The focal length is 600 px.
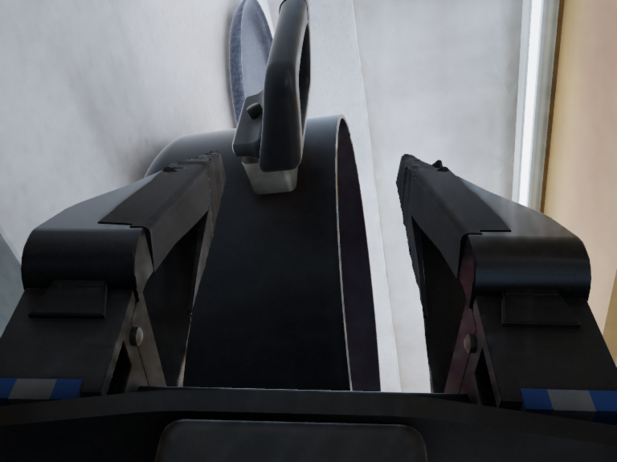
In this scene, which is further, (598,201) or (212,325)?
(598,201)

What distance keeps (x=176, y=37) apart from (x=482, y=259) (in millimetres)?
344

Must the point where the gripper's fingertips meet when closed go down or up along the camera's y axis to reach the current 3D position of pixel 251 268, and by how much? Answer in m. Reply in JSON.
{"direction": "down", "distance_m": 0.037}

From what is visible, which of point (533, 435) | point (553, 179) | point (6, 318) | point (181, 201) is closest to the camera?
point (533, 435)

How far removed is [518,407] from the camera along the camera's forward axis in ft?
0.261

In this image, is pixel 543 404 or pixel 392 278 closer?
pixel 543 404

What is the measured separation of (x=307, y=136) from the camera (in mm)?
301

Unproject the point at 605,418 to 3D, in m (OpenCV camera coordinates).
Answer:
(0.039, 0.025, 0.078)

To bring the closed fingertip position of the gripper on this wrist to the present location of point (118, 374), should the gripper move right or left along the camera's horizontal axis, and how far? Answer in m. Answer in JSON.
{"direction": "left", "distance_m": 0.030}

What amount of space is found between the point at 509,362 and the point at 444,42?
2.438 feet

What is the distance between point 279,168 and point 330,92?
582mm

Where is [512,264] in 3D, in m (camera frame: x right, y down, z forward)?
(0.032, 0.005, 0.093)

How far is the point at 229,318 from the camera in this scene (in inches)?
9.99

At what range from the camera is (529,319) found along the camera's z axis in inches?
3.48

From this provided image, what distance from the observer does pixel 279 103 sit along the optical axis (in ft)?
0.722

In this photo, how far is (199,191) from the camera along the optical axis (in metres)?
0.143

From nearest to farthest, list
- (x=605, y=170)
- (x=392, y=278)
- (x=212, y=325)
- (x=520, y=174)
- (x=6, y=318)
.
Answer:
(x=6, y=318), (x=212, y=325), (x=605, y=170), (x=520, y=174), (x=392, y=278)

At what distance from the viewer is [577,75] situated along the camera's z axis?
2.021ft

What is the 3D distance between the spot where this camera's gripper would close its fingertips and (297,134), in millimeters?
60

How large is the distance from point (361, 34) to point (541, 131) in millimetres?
254

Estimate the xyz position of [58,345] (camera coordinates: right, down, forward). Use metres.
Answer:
(-0.036, 0.017, 0.086)

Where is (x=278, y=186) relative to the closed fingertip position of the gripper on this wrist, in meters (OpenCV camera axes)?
(-0.014, 0.001, 0.092)

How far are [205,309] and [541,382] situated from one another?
0.191 m

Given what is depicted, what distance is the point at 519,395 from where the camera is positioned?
79 mm

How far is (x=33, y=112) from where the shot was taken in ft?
0.735

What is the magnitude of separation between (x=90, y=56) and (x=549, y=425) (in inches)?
10.32

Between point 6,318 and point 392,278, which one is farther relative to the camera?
point 392,278
